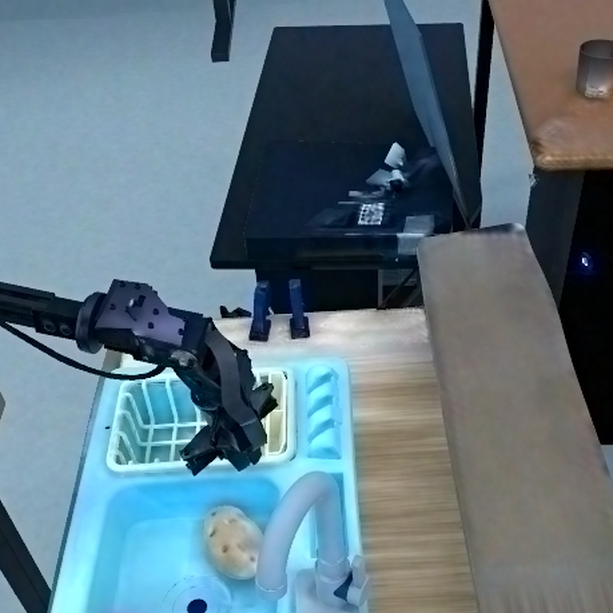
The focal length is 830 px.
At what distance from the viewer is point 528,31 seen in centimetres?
174.9

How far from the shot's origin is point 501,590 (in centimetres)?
64.1

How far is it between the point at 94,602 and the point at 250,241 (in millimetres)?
705

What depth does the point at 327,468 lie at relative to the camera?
0.766 m

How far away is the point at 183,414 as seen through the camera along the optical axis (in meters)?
0.894

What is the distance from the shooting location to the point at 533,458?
0.741 meters

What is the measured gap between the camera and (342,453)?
0.778 m

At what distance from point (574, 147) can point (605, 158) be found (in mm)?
56

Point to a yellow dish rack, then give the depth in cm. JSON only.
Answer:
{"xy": [123, 468], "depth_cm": 77.5}

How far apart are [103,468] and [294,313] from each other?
0.336 m

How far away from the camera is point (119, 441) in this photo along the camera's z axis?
816 mm

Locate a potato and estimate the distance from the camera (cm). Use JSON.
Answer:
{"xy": [235, 558], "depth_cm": 72.5}

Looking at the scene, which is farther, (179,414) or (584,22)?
(584,22)

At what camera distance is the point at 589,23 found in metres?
1.760

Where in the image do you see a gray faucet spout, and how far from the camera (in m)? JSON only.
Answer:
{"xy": [339, 582], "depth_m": 0.622}

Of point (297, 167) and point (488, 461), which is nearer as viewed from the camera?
point (488, 461)

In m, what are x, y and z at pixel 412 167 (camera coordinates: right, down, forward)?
(0.178, -0.232, 1.414)

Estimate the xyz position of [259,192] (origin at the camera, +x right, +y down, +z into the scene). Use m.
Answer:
(-0.076, -0.184, 1.385)

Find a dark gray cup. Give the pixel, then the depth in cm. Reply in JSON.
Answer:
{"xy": [592, 68], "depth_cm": 148.3}

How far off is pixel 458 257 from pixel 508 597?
0.450m

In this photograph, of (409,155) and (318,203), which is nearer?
(318,203)

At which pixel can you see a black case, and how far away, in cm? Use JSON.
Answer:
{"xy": [394, 192], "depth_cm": 135.5}
